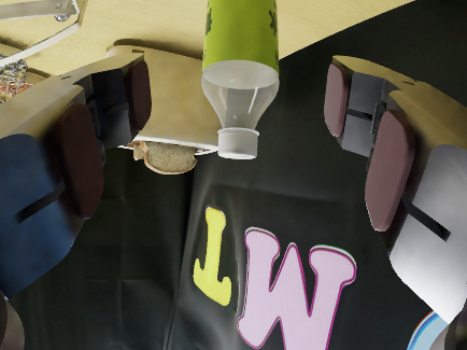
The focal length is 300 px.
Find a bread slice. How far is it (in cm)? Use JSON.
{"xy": [169, 163], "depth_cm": 48.6}
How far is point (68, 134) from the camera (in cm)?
6.4
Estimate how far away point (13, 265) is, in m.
0.056
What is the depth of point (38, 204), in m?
0.061
